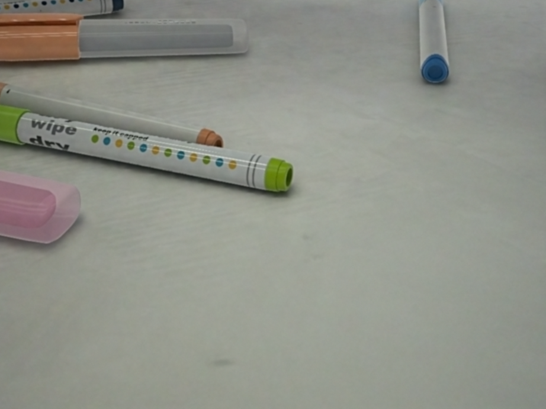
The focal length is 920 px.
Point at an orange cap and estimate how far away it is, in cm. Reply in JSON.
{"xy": [30, 28], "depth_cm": 41.0}
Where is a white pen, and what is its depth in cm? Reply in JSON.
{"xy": [434, 29], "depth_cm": 42.0}
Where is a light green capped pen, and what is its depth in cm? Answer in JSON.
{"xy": [199, 155], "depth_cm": 30.4}
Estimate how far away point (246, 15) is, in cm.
48.3
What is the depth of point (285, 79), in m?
0.40
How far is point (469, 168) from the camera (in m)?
0.32
